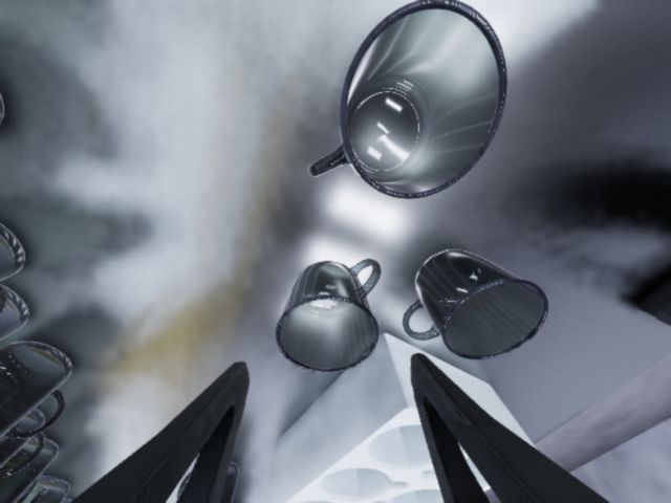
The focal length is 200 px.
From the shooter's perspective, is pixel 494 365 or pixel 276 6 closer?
pixel 276 6

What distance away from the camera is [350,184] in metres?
0.121

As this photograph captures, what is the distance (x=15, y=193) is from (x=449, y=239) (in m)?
0.269

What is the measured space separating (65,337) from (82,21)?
0.216 meters

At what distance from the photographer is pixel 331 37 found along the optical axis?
0.093 meters

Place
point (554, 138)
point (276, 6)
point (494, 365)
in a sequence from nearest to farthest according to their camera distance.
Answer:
point (276, 6) < point (554, 138) < point (494, 365)

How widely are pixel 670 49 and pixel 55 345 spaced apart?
444 mm

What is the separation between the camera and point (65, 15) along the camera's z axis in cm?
8.7

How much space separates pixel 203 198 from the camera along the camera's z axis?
12.1 cm

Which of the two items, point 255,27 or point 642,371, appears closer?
point 255,27

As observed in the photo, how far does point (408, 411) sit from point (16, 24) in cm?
27.3

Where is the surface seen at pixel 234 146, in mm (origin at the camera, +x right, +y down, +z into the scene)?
(-56, -59, 110)

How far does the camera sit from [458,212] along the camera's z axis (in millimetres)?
130

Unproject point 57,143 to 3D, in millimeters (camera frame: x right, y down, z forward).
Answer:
(-150, -58, 107)

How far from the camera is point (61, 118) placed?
10.2 centimetres

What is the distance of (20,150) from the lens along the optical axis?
0.352 feet

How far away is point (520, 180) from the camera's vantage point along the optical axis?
0.123 meters
